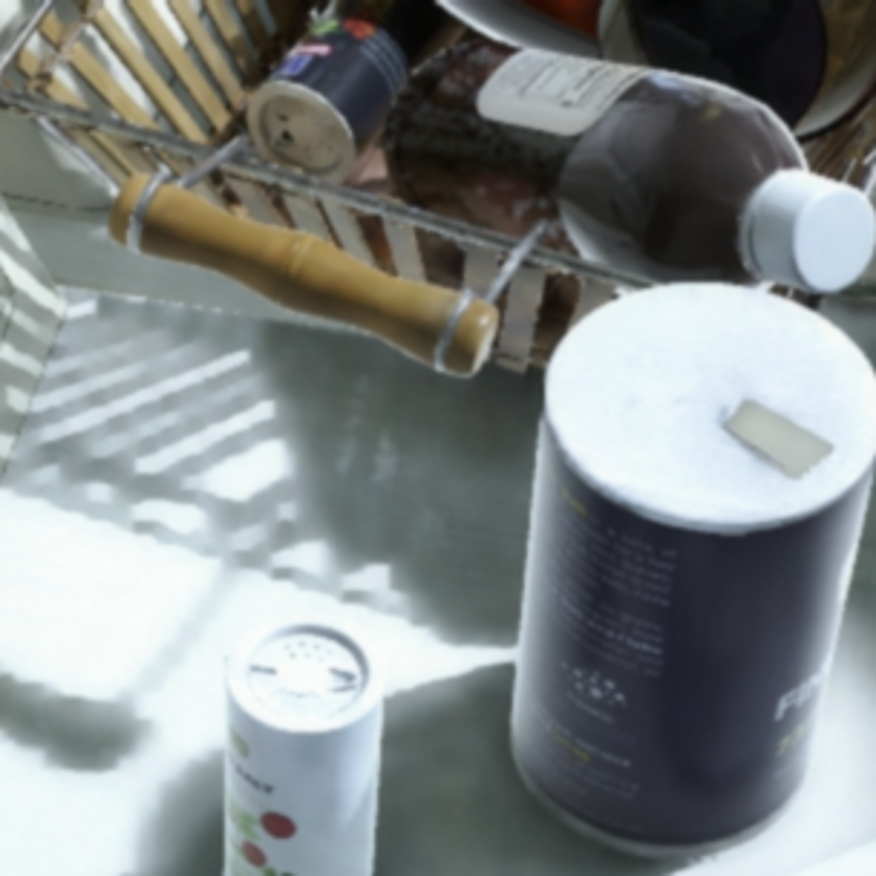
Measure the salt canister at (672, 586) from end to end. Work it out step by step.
Physical size: about 15.8 cm
Edges: (614, 849), (740, 285)
Size in the image = sqrt((740 - 614)^2 + (849 - 285)^2) = 578 px
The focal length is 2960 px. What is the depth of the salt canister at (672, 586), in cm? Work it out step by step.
Depth = focal length * physical size / size in the image = 2960 * 15.8 / 578 = 80.9 cm
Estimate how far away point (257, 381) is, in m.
0.937
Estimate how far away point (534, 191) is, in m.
0.854
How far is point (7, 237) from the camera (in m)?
0.932
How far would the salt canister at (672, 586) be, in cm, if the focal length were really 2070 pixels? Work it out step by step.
Depth = focal length * physical size / size in the image = 2070 * 15.8 / 578 = 56.6 cm
